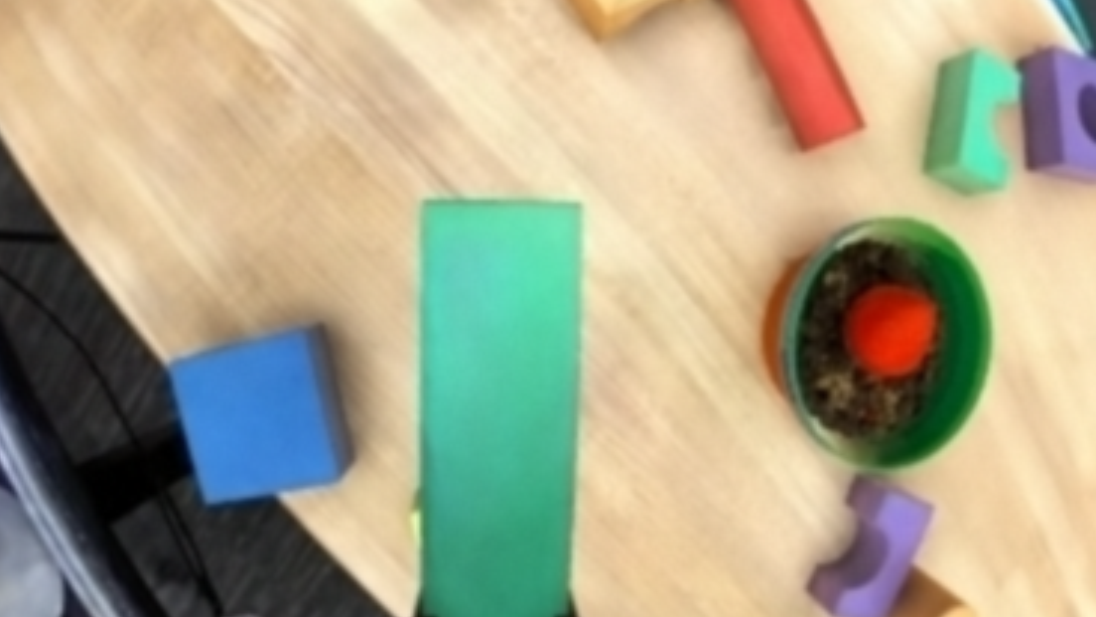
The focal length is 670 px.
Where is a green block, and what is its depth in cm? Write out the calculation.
Position in the image: (492, 609)
Endpoints: (419, 473), (574, 473)
Size in the image = 574 − 419 = 155 px
True size ≈ 3.6 cm
Distance from the camera = focal length × true size ÷ size in the image = 670 × 3.6 ÷ 155 = 15.6 cm
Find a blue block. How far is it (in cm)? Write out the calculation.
Position in the image: (245, 418)
Endpoints: (245, 339), (283, 491)
Size in the image = √((283 − 245)² + (491 − 339)²) = 157 px
True size ≈ 7.5 cm
Distance from the camera = focal length × true size ÷ size in the image = 670 × 7.5 ÷ 157 = 32.0 cm
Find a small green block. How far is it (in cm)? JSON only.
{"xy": [969, 117], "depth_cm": 28.8}
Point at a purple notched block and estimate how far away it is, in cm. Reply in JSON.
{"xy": [886, 564], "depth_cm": 31.1}
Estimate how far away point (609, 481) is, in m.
0.346
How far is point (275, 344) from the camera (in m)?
0.303
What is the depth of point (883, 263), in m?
0.295
